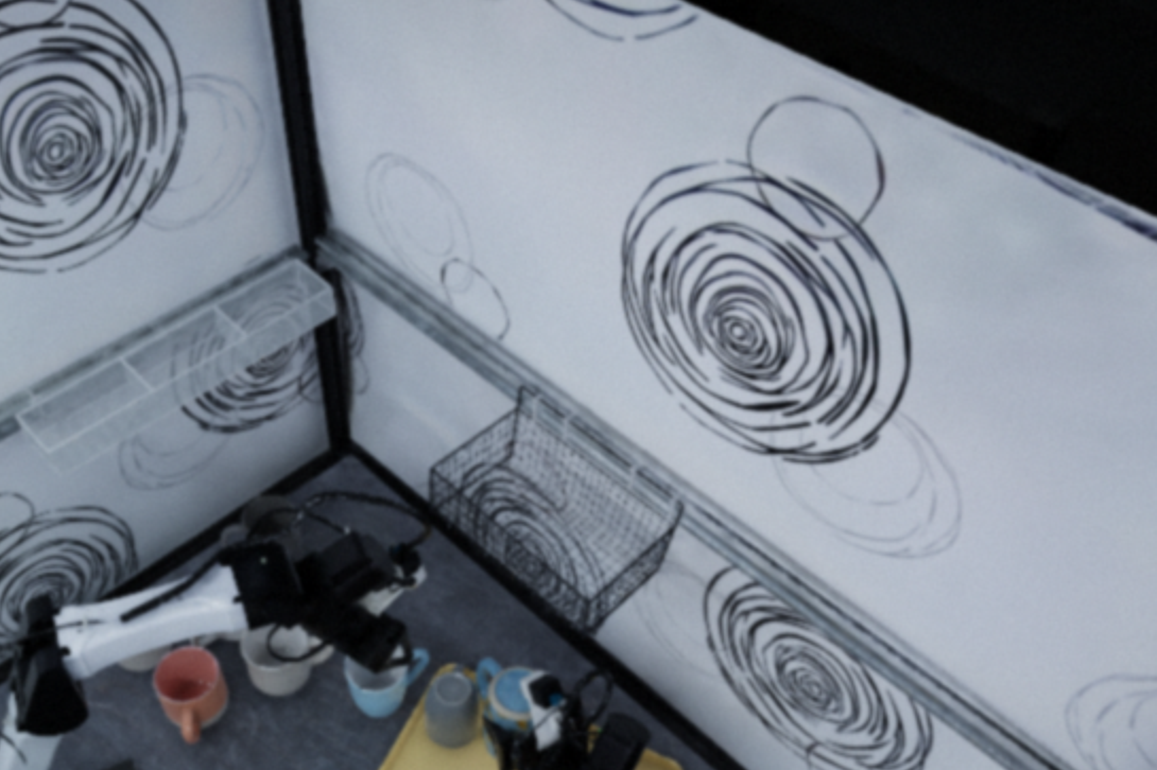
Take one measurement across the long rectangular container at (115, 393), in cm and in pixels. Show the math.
Actual span ≈ 45.1 cm
Opposite edges: (35, 447), (329, 284)
Span in pixels = √((329 − 35)² + (447 − 284)²) = 336 px
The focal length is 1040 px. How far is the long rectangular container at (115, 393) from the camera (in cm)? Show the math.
Depth = focal length × actual span ÷ span in pixels = 1040 × 45.1 ÷ 336 = 139.6 cm
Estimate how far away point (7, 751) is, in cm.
113.7
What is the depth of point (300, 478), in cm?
181.1
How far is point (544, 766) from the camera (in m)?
1.258
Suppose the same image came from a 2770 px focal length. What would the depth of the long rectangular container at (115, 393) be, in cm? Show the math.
Depth = focal length × actual span ÷ span in pixels = 2770 × 45.1 ÷ 336 = 371.8 cm
